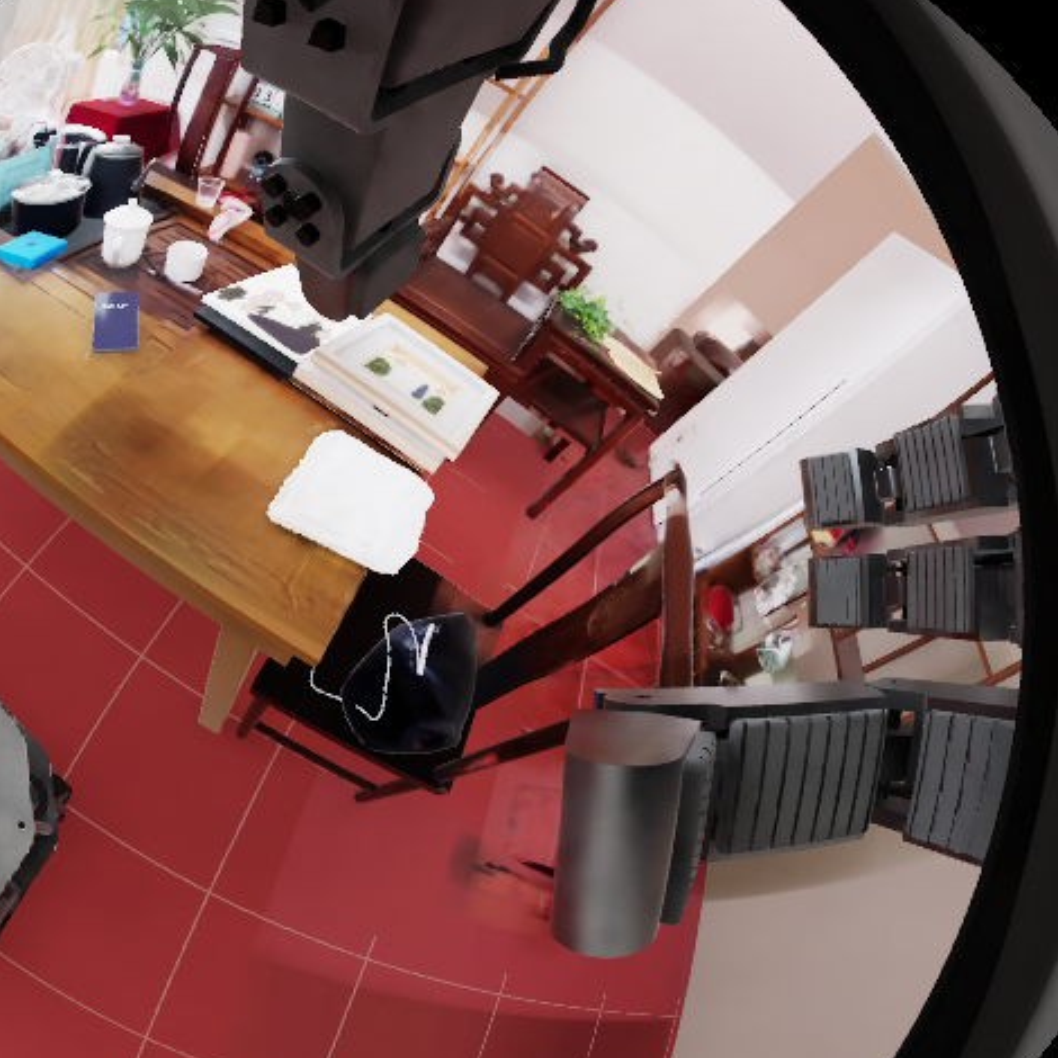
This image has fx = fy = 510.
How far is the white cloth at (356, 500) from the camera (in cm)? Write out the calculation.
True size ~ 18.9 cm
Opposite edges: (295, 470), (420, 532)
Size in the image = sqrt((420 - 295)**2 + (532 - 470)**2) = 140 px
Depth = focal length * true size / size in the image = 510 * 18.9 / 140 = 68.8 cm
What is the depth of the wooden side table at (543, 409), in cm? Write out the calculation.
True size ~ 39.9 cm
Opposite edges: (515, 382), (596, 461)
Size in the image = sqrt((596 - 515)**2 + (461 - 382)**2) = 113 px
Depth = focal length * true size / size in the image = 510 * 39.9 / 113 = 180.1 cm
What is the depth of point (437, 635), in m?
0.877
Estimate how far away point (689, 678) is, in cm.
47.4
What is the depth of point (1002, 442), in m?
0.065
